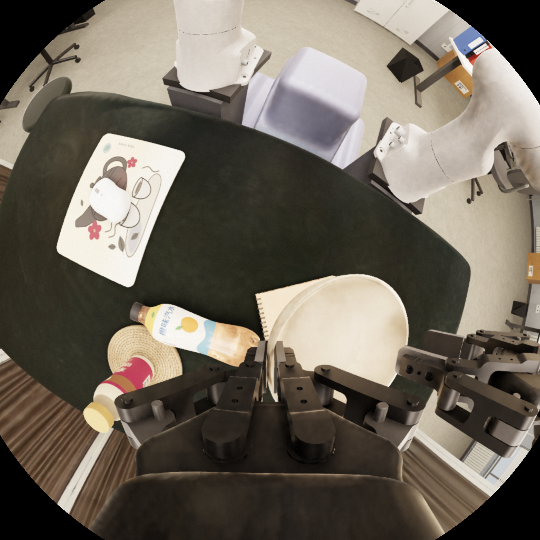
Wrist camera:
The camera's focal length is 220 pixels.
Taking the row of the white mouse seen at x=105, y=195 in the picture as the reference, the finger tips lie below it.
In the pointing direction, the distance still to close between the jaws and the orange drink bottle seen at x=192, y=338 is 5.9 inches.
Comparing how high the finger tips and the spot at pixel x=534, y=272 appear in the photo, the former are lower.
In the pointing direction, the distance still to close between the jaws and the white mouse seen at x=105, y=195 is 5.7 inches.
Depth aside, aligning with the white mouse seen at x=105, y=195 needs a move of 11.2 inches left and 7.2 inches up.
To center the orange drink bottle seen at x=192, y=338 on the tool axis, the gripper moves 4.6 inches left and 1.8 inches down.
